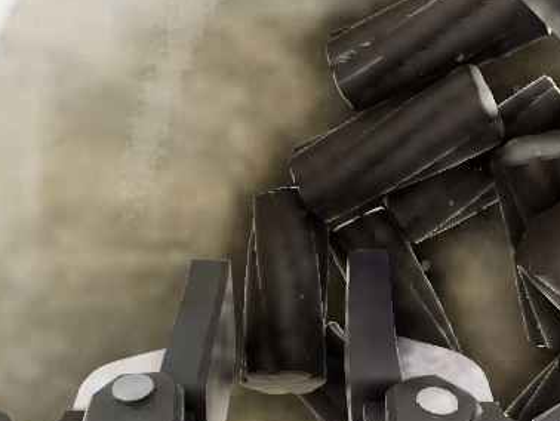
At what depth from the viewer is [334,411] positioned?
0.144 meters

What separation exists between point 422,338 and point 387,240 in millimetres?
20

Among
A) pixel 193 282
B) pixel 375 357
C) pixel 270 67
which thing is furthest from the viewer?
pixel 270 67

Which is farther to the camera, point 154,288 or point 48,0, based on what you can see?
point 154,288

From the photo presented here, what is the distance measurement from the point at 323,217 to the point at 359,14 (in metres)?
0.040

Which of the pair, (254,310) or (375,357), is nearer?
(375,357)

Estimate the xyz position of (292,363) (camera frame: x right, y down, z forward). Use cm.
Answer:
(0.2, 2.7, 13.1)

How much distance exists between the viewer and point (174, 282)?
147 mm

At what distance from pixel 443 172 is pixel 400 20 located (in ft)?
0.095

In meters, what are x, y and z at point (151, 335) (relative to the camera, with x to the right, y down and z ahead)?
(-0.024, 0.024, 0.142)

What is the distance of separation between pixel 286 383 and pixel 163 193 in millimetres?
42

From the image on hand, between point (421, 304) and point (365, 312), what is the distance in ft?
0.108

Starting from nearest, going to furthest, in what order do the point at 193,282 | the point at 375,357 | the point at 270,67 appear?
the point at 375,357
the point at 193,282
the point at 270,67

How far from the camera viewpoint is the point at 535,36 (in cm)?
12.6

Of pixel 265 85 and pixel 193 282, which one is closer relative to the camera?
pixel 193 282

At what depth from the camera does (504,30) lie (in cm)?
12.6

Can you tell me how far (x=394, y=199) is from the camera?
0.143m

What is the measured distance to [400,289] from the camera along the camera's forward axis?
143 mm

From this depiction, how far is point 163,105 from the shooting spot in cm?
13.4

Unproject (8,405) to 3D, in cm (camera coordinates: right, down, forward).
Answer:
(-4.2, 3.0, 11.6)

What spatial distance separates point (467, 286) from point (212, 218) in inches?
2.14

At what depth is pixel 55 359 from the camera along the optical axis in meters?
0.125

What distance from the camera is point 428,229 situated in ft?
0.471
